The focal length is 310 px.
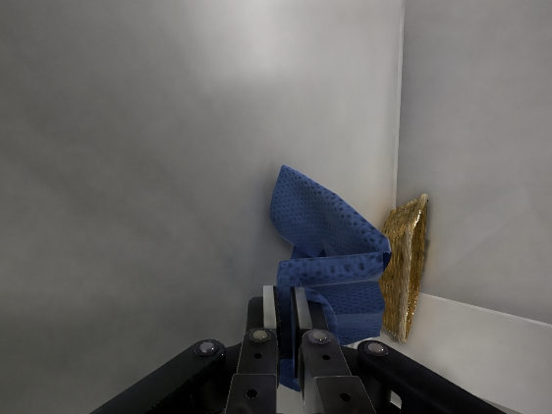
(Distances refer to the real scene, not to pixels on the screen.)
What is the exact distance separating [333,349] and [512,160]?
552 millimetres

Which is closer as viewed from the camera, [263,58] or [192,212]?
[192,212]

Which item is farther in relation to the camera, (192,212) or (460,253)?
(460,253)

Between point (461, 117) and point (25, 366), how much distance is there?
599 mm

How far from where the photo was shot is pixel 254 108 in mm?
204

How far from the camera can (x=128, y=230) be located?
0.135 metres

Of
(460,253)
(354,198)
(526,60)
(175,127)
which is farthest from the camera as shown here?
(460,253)

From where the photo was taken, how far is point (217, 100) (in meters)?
0.174

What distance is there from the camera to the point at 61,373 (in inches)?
4.63

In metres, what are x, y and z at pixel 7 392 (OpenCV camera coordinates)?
(-0.092, 0.064, 0.103)

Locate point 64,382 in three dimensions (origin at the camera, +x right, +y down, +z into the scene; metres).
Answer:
(-0.083, 0.069, 0.119)

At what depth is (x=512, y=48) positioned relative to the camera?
45.2 cm

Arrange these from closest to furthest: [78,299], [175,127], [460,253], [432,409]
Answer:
[432,409] → [78,299] → [175,127] → [460,253]

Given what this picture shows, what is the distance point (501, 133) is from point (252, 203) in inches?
18.80

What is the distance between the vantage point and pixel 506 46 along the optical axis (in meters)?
0.454

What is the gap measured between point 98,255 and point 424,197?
554mm

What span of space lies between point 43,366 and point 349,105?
1.115ft

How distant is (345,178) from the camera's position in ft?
1.219

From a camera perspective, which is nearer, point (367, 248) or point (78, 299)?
point (78, 299)

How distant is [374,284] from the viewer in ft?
0.578

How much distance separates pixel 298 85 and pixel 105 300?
20.2cm

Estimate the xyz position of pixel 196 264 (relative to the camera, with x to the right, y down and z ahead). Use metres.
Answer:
(-0.045, 0.033, 0.175)

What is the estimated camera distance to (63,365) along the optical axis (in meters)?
0.118
